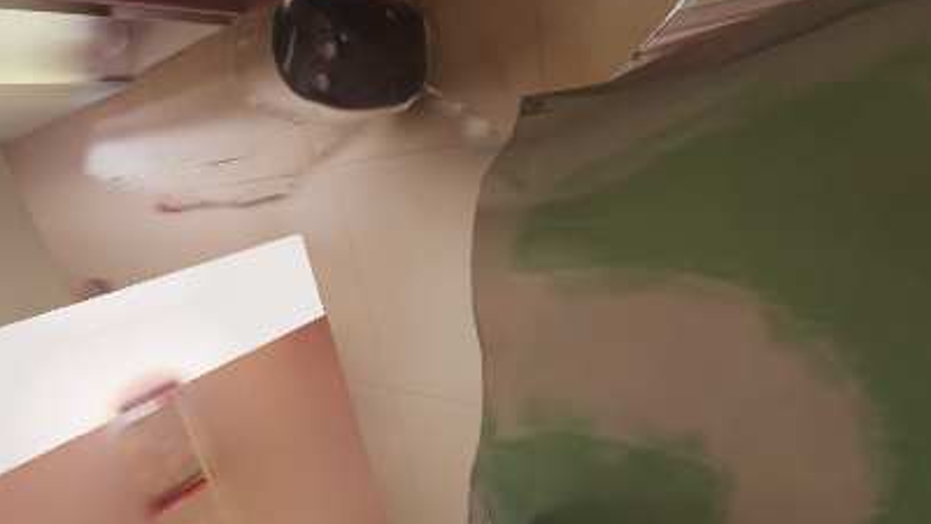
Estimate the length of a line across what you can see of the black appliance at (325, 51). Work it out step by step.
Real span ≈ 36.4 cm
Edges: (269, 51), (427, 51)
Span in pixels = 427 − 269 = 158 px
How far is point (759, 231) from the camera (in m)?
0.075
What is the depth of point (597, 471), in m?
0.093
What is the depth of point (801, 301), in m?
0.077
